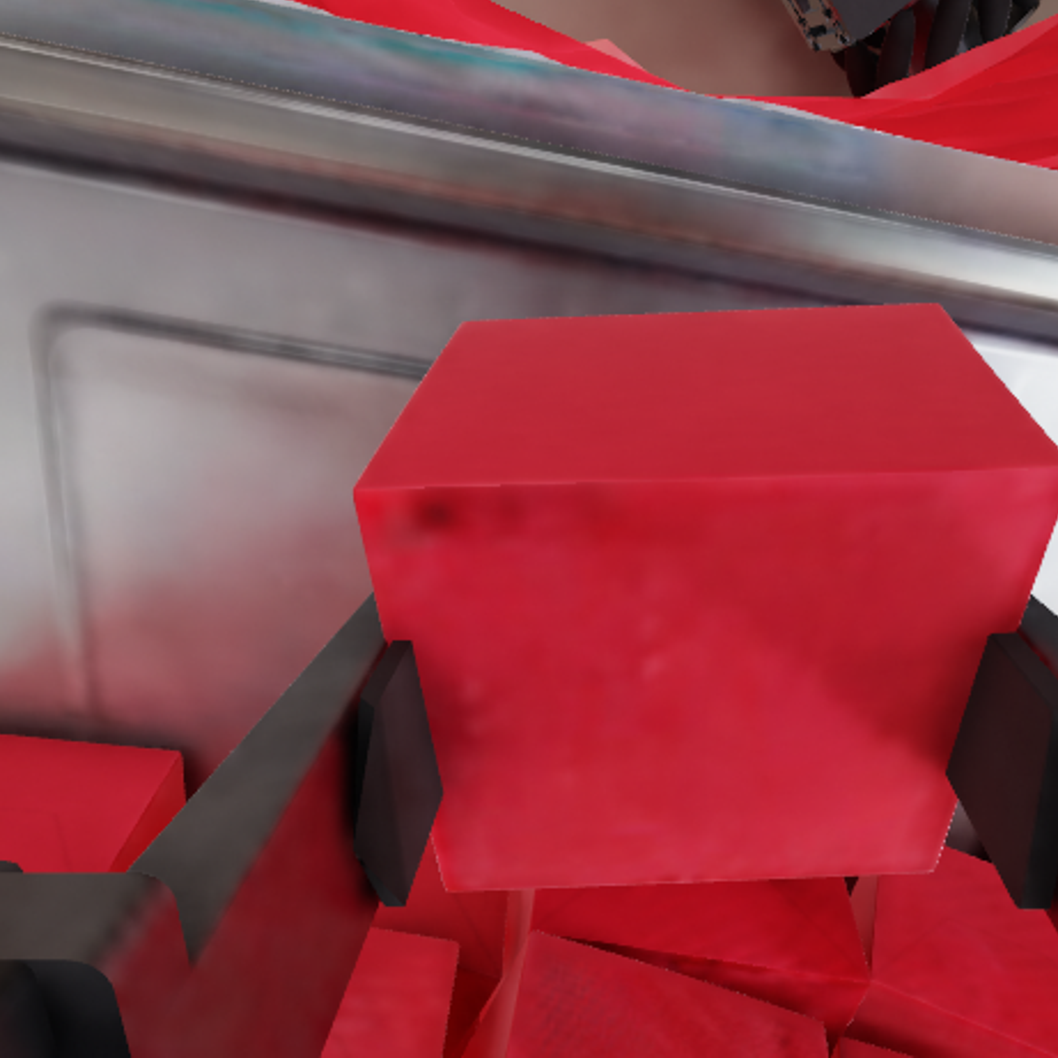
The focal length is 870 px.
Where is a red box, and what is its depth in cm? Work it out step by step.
Position in the image: (827, 538)
Edge pixels: (378, 609), (1034, 583)
Size in the image = sqrt((1034 - 378)^2 + (609 - 583)^2) = 657 px
Real size ≈ 6.6 cm
Distance = focal length * real size / size in the image = 870 * 6.6 / 657 = 8.7 cm
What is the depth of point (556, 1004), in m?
0.161
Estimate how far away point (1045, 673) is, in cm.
8.4
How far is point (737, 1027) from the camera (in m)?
0.175
